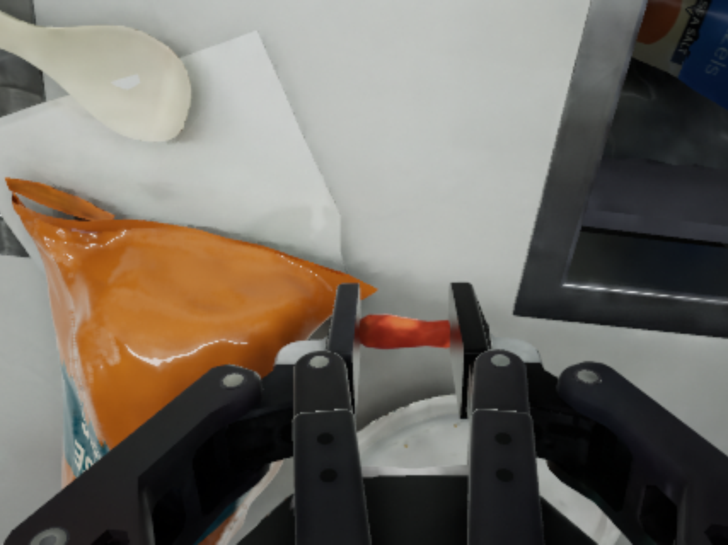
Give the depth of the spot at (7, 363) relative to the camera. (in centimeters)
29.4 cm

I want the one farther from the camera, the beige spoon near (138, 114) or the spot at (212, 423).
The beige spoon near (138, 114)

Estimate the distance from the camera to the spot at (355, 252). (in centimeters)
25.8 cm

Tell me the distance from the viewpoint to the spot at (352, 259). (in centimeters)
26.0 cm

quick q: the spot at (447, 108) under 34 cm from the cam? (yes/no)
Yes

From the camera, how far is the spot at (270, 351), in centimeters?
21.0 cm

